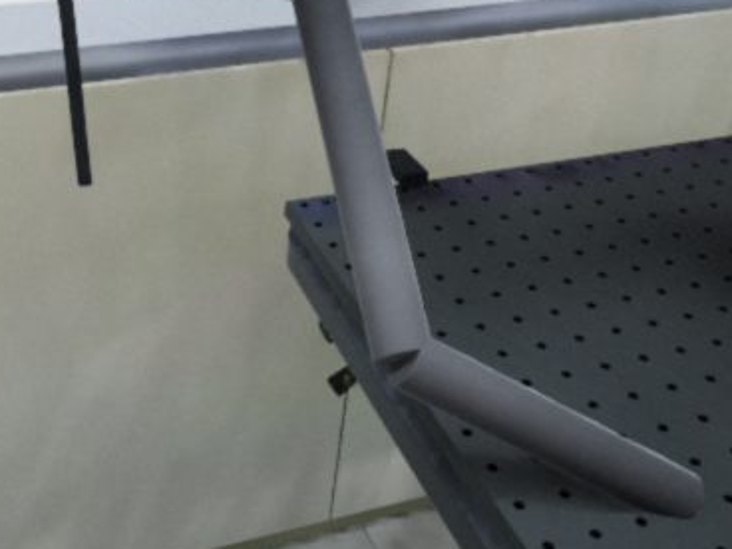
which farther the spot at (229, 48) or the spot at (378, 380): spot at (229, 48)
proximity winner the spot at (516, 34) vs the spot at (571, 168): spot at (571, 168)
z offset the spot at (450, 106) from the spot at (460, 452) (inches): 22.1
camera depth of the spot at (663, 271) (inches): 26.3
